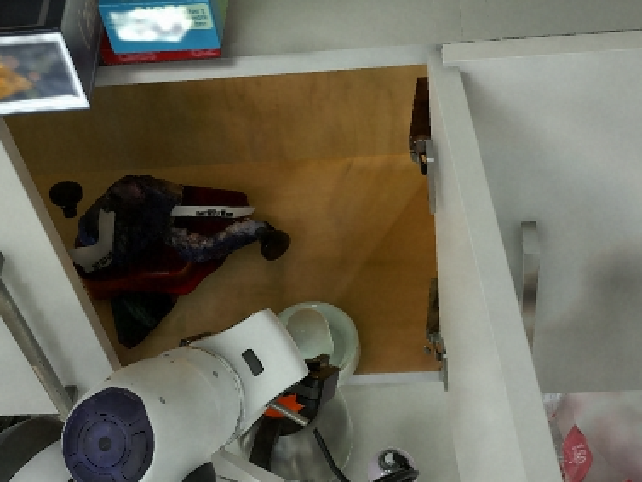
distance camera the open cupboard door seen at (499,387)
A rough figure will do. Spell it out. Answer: Sixty-two centimetres
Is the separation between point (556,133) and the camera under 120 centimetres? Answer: Yes
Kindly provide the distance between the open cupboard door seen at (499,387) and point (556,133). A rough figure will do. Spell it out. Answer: Twenty-six centimetres
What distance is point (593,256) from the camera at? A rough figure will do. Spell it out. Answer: Ninety-three centimetres
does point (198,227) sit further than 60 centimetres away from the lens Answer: Yes
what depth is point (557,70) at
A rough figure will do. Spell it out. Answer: Seventy-six centimetres
